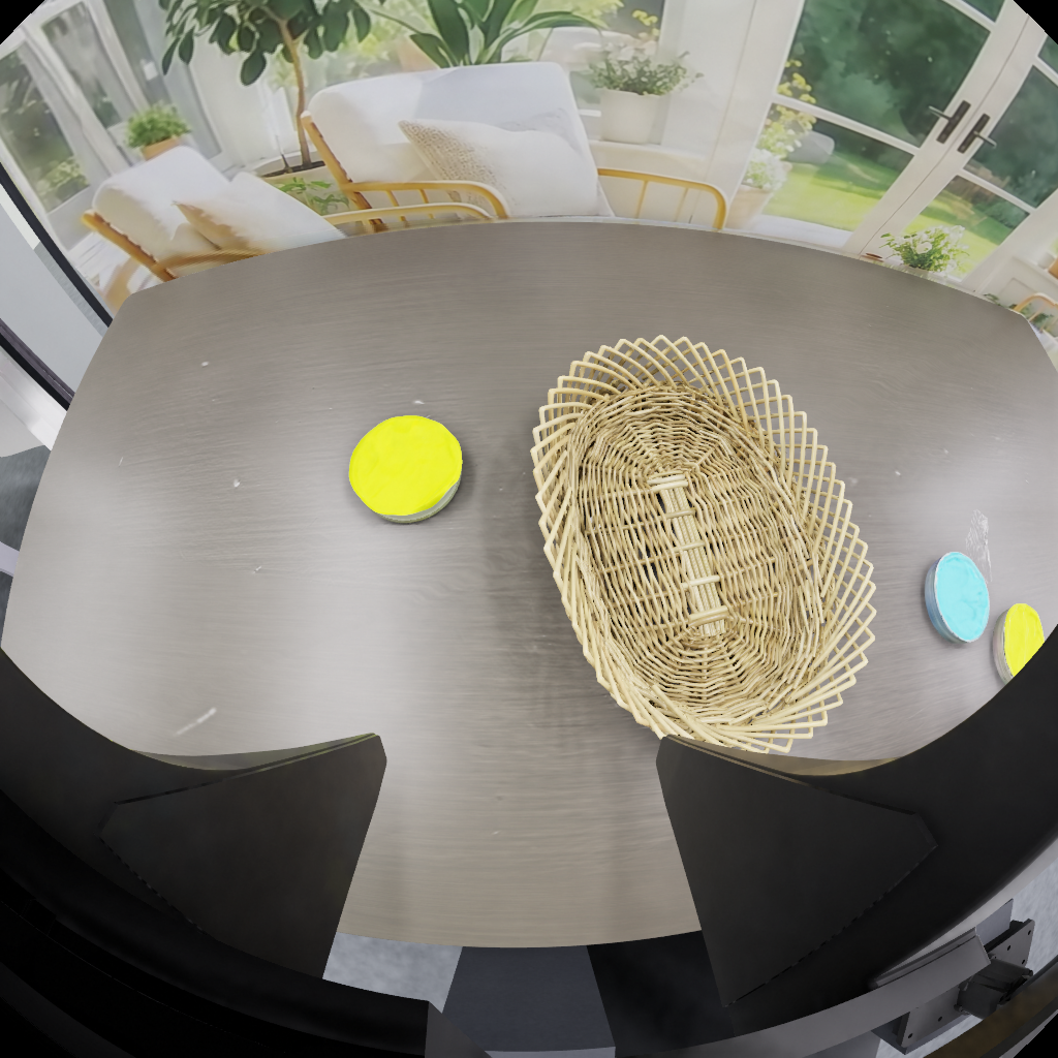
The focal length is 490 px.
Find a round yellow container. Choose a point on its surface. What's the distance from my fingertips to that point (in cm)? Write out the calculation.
Where the fingertips would meet: pixel (520, 752), depth ≈ 11.9 cm
Round yellow container: pixel (414, 470), depth ≈ 37.7 cm
Ahead = object depth - fingertip depth = 37.7 - 11.9 = 25.8 cm
Right of the fingertips ≈ -8.7 cm
Down from the fingertips ≈ -10.3 cm
Distance = √(ahead² + right² + down²) = √(25.8² + (-8.7)² + (-10.3)²) = 29.1 cm
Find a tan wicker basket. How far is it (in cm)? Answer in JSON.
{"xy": [665, 709], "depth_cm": 29.6}
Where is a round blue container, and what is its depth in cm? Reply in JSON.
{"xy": [966, 589], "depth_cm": 33.6}
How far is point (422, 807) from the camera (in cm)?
30.1
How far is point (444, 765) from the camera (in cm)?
31.3
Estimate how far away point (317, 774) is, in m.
0.08
